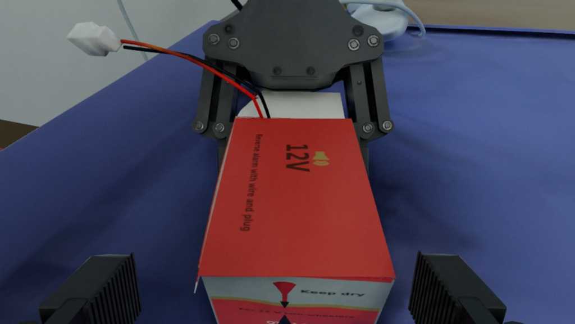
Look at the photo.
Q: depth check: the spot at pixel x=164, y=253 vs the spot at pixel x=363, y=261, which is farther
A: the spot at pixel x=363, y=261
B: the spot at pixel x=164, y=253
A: B
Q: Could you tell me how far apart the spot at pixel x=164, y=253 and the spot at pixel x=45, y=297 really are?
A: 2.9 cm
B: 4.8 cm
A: B
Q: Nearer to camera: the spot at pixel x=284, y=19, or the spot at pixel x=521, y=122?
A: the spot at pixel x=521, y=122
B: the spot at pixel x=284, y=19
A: B
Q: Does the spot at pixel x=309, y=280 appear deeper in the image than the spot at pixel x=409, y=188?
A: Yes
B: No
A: B
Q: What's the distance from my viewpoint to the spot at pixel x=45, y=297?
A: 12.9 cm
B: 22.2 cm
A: A
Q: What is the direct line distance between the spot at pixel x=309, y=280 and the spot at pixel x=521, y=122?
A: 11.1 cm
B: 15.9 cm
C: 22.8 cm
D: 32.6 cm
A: C
